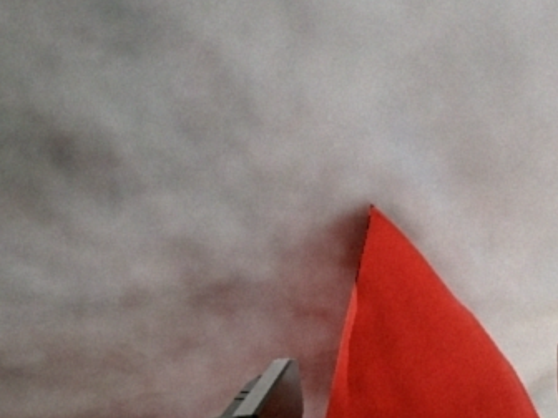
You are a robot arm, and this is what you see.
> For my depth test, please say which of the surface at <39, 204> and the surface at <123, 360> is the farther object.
My answer is the surface at <123, 360>.
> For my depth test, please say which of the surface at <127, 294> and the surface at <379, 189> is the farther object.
My answer is the surface at <127, 294>.
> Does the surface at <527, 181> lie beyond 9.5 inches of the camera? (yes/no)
no
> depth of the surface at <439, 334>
It's 4.5 inches away.
